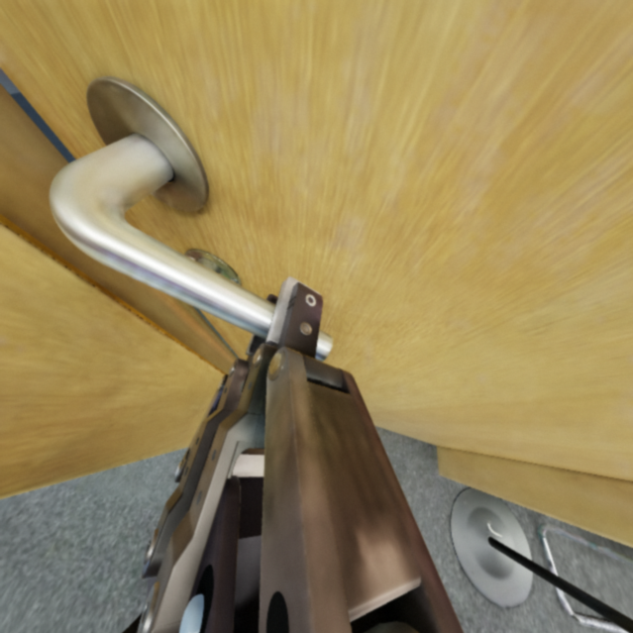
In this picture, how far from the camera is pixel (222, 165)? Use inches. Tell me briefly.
It's roughly 3.4 inches from the lens.
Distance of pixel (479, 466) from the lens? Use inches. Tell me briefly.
About 27.9 inches.
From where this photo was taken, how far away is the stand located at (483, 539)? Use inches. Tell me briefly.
I'd estimate 30.6 inches.
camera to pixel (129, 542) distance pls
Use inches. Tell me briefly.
Approximately 26.2 inches.
